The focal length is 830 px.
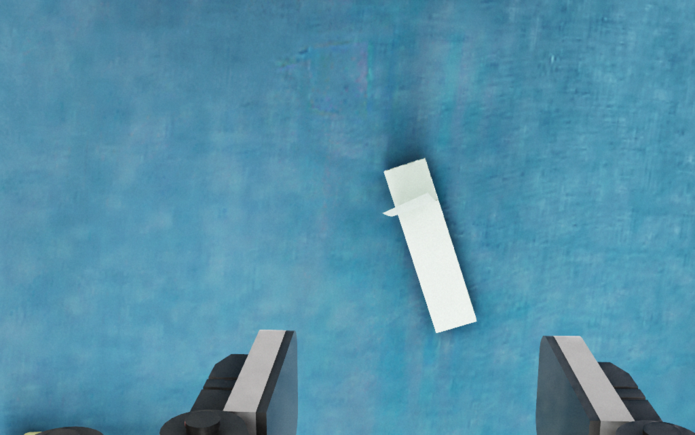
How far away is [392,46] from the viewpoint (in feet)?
1.217

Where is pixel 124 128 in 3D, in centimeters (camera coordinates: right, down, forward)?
(-10.4, -4.2, 38.8)

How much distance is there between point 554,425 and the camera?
0.146 m

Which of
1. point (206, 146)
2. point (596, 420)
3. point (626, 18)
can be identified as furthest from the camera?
point (206, 146)

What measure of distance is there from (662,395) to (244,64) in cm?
24.1

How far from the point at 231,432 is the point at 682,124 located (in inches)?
11.88

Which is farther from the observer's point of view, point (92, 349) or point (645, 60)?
point (92, 349)

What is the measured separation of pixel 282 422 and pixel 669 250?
0.896 ft

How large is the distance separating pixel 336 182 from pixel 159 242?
8.9cm

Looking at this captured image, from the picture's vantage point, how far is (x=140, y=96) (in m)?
0.386

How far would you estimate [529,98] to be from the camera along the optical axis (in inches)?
14.46

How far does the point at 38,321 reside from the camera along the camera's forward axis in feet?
1.323

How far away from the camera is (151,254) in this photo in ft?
1.291

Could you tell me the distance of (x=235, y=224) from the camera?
0.388 metres

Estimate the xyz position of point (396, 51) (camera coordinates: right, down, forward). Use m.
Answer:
(0.022, -0.074, 0.371)

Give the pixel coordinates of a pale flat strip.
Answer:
(404, 190)

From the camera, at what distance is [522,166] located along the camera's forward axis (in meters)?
0.371
